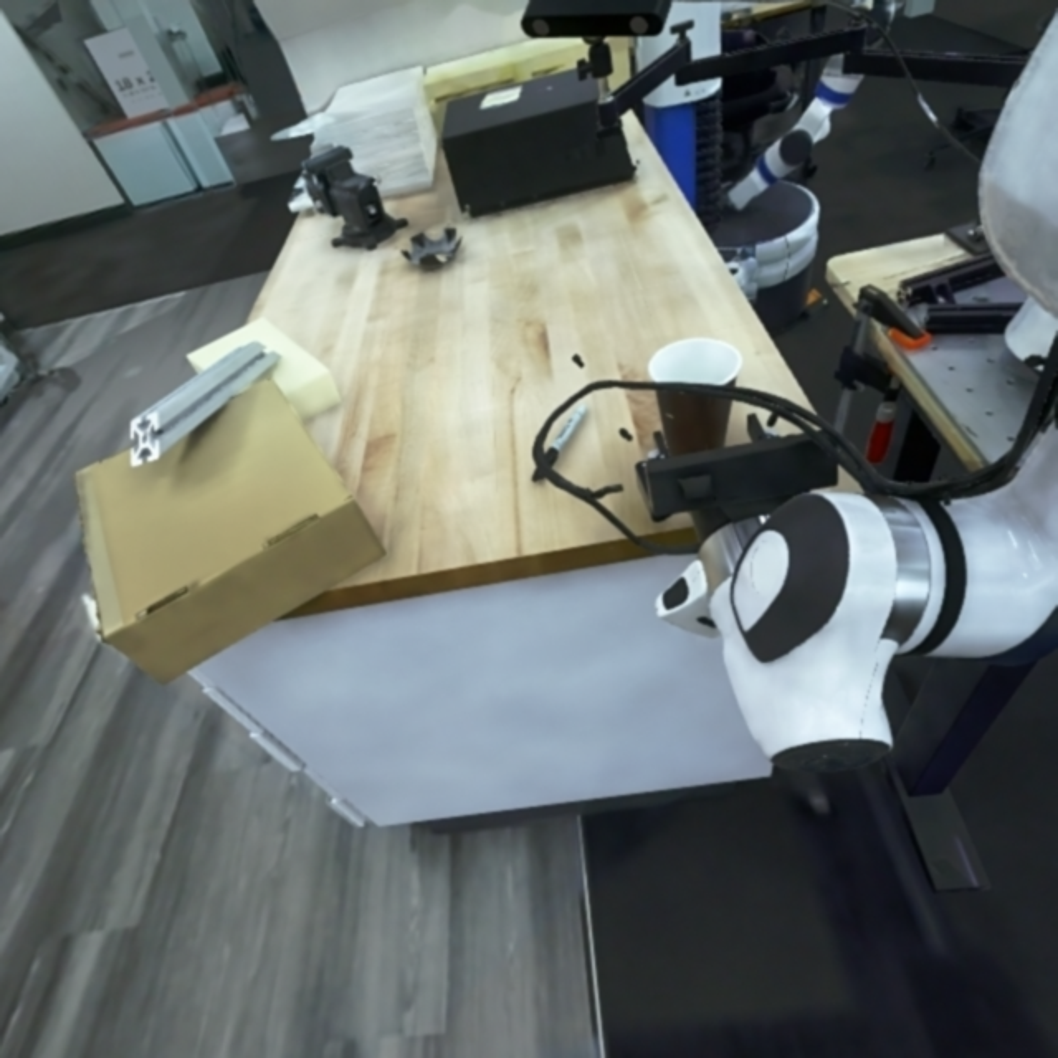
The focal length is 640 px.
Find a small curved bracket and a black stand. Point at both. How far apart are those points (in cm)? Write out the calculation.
Small curved bracket: at (427, 250), depth ≈ 118.2 cm
Black stand: at (366, 230), depth ≈ 125.6 cm
Offset across the image ≈ 15.1 cm
Depth offset = 125.6 − 118.2 = 7.4 cm
Straight-line distance = √(offset across the image² + depth offset²) = √(15.1² + 7.4²) = 16.8 cm
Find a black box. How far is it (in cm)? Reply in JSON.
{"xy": [533, 136], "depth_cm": 115.8}
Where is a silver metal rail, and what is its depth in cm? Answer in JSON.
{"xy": [194, 405], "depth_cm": 75.3}
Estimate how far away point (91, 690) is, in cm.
180.1
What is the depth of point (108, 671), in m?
1.835
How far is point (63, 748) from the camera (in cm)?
168.6
